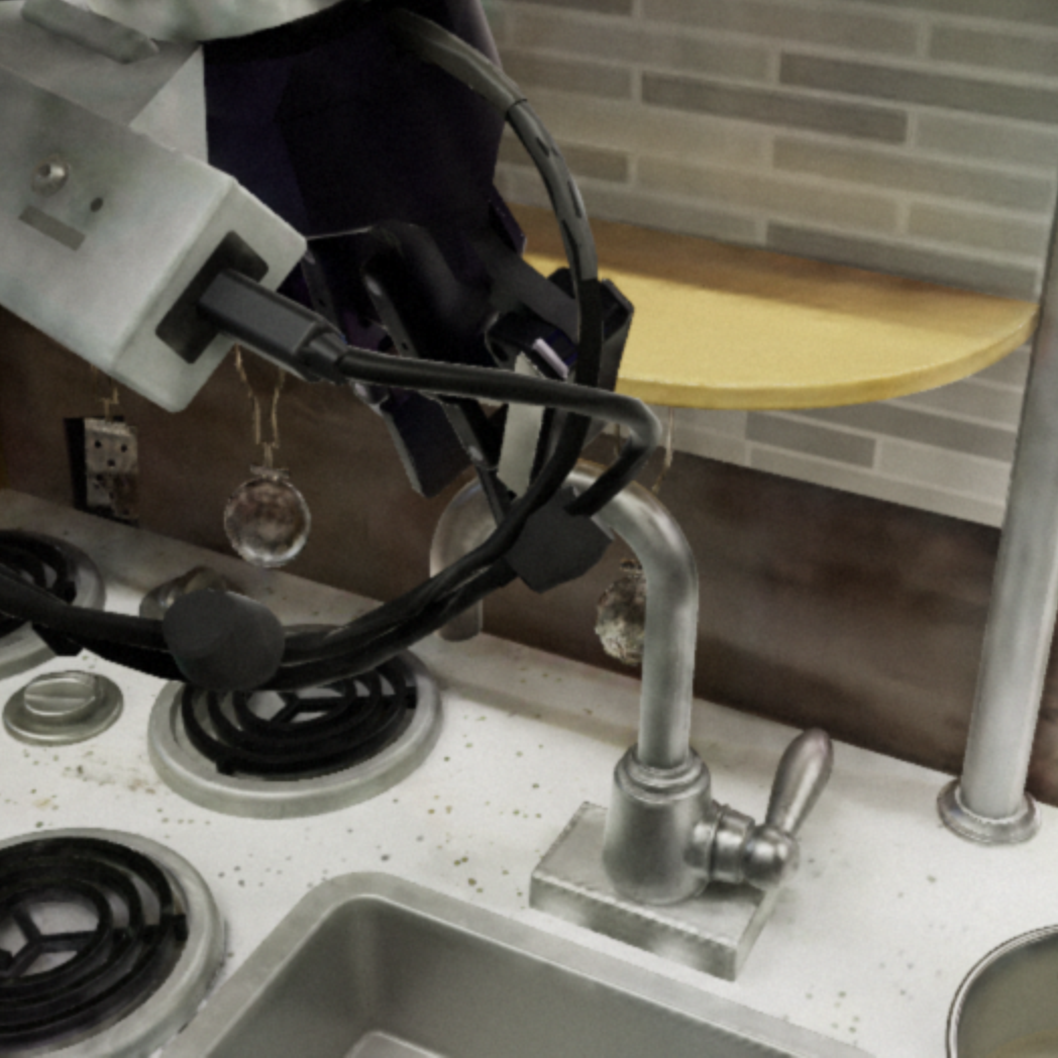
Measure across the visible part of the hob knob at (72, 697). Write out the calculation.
Physical span ≈ 3.5 cm
Edges: (24, 697), (102, 697)
Apparent span = 102 − 24 = 78 px
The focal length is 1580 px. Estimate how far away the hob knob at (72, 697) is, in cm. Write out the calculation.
Depth = focal length × physical span ÷ apparent span = 1580 × 3.5 ÷ 78 = 70.9 cm
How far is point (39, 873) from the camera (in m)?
0.630
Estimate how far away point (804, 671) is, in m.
0.734
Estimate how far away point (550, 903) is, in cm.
63.7
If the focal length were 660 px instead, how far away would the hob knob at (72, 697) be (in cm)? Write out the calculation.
Depth = focal length × physical span ÷ apparent span = 660 × 3.5 ÷ 78 = 29.6 cm
